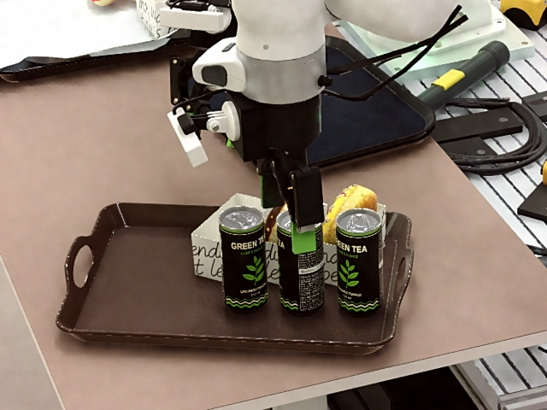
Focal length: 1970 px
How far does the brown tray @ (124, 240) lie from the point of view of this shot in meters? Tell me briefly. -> Maybe 2.43 meters.
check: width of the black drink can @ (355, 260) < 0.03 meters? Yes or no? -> No
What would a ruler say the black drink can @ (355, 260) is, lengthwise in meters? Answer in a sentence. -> That's around 0.13 meters.
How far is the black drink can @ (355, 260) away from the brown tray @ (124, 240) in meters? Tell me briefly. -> Somewhere around 0.35 meters.
